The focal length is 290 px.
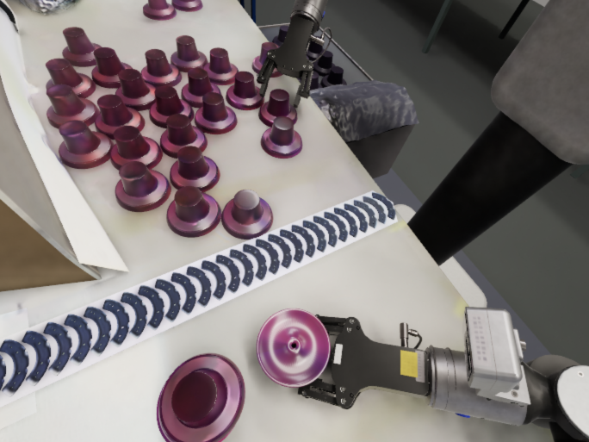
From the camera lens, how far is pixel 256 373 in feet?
1.09

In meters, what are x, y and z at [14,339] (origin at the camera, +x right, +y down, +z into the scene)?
(-0.309, 0.131, 0.325)

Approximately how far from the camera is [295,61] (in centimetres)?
53.7

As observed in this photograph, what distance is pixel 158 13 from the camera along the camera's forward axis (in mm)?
721

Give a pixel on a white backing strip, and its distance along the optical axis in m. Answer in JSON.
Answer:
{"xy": [128, 342], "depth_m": 0.335}

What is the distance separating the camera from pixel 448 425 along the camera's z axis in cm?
32.3

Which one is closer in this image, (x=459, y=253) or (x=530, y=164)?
(x=530, y=164)

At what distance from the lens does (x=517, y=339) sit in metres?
0.17

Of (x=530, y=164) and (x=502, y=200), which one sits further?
(x=502, y=200)

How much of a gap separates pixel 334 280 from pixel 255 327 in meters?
0.13

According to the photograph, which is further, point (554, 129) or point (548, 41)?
point (554, 129)

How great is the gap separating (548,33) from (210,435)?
1.806 feet

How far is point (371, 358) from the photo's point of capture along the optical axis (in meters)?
0.30

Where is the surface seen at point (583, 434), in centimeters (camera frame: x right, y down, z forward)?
(22.7, 16.8, 21.4)

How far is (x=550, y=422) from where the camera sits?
0.25 metres

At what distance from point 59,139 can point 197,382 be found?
47.7 centimetres

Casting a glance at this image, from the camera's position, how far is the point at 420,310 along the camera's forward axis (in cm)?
39.4

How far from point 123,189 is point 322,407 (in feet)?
1.31
